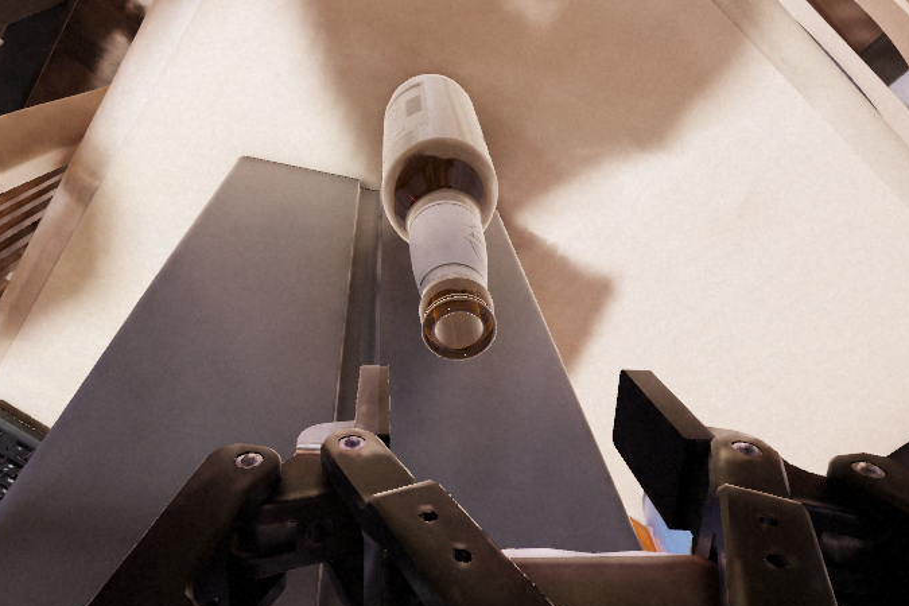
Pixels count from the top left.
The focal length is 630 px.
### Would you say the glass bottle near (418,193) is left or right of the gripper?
Left

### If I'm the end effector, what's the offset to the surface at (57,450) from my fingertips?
Left by 133 mm, then down by 30 mm, then forward by 19 mm

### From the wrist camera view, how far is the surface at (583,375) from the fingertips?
395 mm

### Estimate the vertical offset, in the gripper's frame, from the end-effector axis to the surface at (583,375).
Down by 148 mm

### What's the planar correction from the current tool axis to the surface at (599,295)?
Right by 138 mm, then down by 69 mm

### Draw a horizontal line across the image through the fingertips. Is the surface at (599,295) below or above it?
Above

